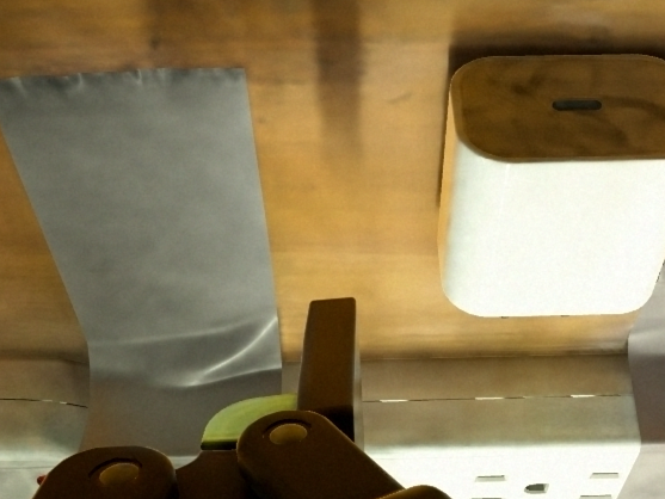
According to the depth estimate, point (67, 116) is 18.2 centimeters from the camera.
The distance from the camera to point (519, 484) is 23.8 centimeters.
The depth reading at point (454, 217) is 16.9 centimeters.
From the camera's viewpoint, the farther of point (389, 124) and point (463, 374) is point (463, 374).
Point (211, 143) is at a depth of 18.7 centimeters.
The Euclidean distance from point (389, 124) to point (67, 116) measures 6.0 centimeters.
